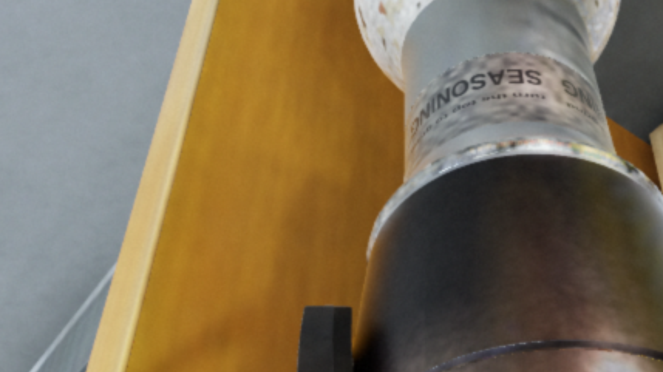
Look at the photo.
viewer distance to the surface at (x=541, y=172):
16.7 cm
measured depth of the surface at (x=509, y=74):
19.8 cm
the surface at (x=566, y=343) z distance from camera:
13.8 cm
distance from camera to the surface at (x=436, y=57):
21.3 cm
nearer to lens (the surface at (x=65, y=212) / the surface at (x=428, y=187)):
the surface at (x=428, y=187)
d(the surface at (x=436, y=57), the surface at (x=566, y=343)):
8.7 cm
